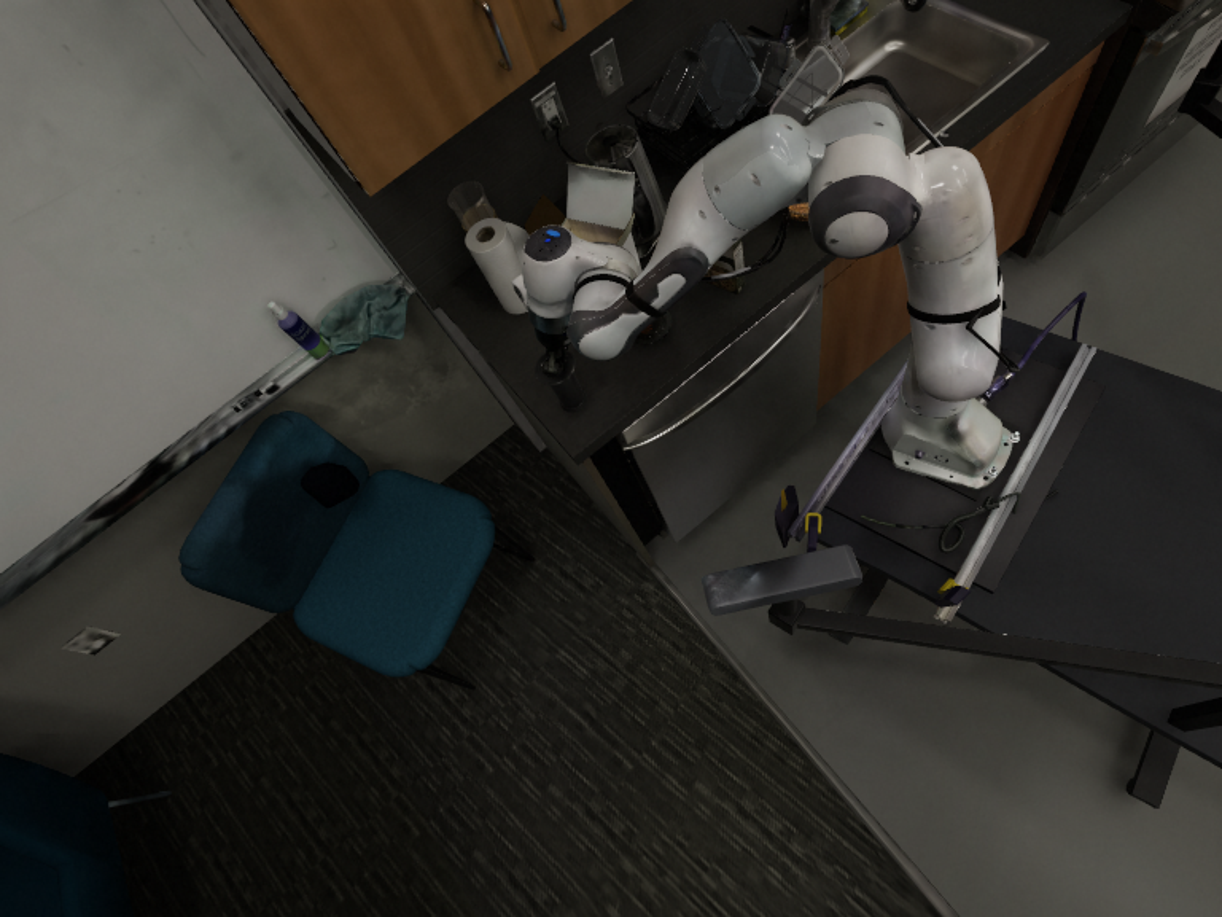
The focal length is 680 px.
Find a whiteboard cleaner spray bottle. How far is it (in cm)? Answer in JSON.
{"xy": [311, 338], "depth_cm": 165.4}
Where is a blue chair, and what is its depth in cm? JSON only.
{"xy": [368, 543], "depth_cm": 189.7}
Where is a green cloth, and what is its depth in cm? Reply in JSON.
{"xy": [373, 301], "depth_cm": 168.8}
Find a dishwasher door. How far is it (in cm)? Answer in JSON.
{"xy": [675, 460], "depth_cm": 165.3}
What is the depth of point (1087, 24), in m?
1.54
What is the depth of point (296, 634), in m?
2.34
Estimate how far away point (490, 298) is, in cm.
161.3
